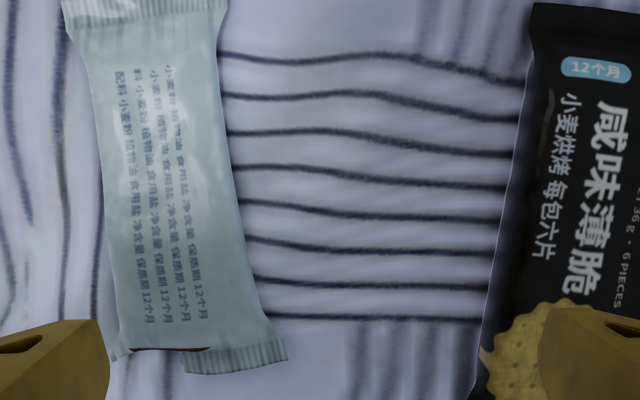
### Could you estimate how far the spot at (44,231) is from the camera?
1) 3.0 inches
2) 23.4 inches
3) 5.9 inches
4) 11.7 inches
3) 5.9 inches

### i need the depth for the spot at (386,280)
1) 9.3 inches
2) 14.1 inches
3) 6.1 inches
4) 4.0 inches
3) 6.1 inches

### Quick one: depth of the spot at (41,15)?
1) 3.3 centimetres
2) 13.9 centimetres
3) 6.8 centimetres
2) 13.9 centimetres

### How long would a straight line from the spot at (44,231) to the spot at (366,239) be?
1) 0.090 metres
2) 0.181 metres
1) 0.090 metres

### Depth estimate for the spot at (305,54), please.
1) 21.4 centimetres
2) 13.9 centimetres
2) 13.9 centimetres

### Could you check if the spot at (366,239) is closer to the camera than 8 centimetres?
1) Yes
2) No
2) No

